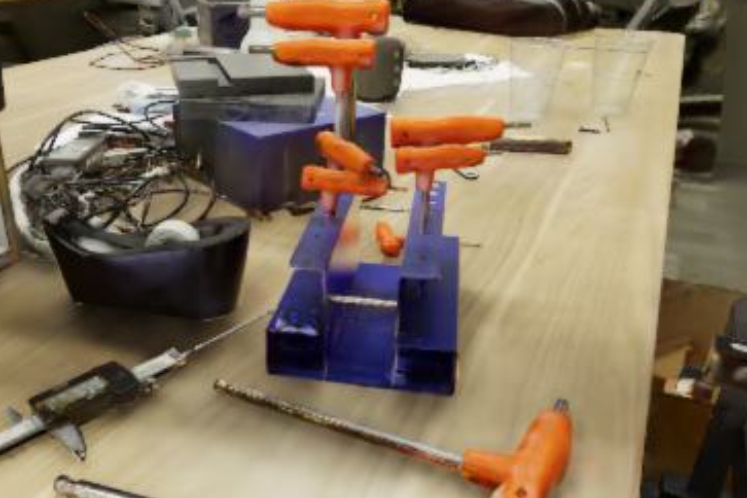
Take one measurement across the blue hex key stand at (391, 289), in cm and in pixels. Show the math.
Real span ~ 12.6 cm
Edge pixels: (284, 289), (458, 289)
Span in the image = 458 - 284 = 174 px
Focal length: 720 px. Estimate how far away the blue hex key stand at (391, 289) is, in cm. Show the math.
Depth = focal length * real span / span in the image = 720 * 12.6 / 174 = 52.1 cm
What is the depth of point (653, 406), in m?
0.855
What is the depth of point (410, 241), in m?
0.478
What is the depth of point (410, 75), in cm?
139.8
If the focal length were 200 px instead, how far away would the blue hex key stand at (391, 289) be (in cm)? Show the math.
Depth = focal length * real span / span in the image = 200 * 12.6 / 174 = 14.5 cm
